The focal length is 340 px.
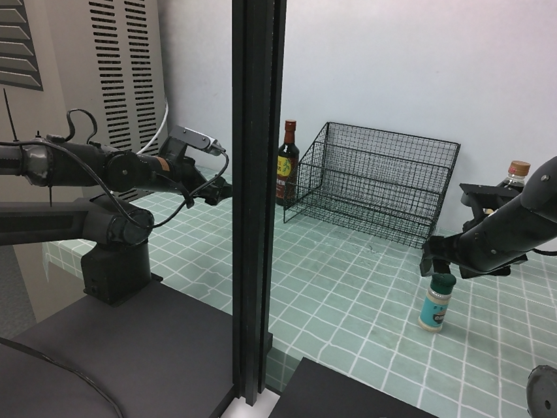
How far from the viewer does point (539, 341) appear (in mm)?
546

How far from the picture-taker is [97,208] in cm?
48.0

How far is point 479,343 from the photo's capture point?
53.7cm

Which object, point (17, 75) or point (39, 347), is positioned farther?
point (17, 75)

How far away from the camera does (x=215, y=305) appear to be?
0.59m

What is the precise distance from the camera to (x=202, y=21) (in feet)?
3.52

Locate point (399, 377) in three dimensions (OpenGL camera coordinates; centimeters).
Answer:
(17.3, -23.8, -47.1)

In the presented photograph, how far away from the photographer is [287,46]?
96.1 cm

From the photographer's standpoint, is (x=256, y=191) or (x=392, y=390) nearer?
(x=256, y=191)

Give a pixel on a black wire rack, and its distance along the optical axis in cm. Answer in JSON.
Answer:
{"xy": [431, 225], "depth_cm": 67.9}

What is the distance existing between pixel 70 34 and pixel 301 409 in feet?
3.13

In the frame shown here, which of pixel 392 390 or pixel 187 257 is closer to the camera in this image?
pixel 392 390

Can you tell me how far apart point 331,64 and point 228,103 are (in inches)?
14.95

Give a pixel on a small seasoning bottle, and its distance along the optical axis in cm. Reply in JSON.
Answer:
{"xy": [433, 302], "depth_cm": 53.2}

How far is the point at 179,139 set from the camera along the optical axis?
565mm

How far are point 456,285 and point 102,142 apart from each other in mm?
978

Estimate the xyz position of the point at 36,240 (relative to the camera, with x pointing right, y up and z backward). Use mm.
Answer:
(-298, -39, -421)

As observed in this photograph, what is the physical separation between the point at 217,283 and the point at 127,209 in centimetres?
23.0

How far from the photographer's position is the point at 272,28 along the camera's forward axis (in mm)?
246
